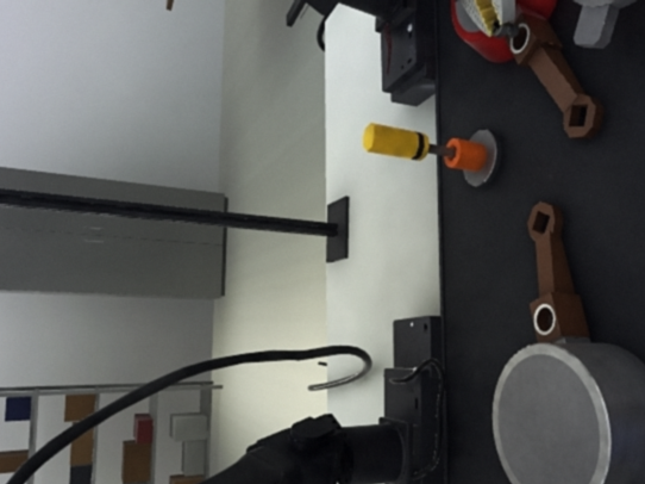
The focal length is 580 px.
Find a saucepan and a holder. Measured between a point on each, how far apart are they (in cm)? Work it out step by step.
Saucepan: at (605, 458), depth ≈ 36.1 cm
Holder: at (478, 165), depth ≈ 57.1 cm
Offset across the image ≈ 23.0 cm
Depth offset = 57.1 - 36.1 = 21.0 cm
Total distance = √(offset across the image² + depth offset²) = √(23.0² + 21.0²) = 31.1 cm
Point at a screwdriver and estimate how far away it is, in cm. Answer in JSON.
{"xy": [415, 141], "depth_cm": 53.4}
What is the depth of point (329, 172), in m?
1.020
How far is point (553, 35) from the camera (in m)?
0.496
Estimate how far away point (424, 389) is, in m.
0.621
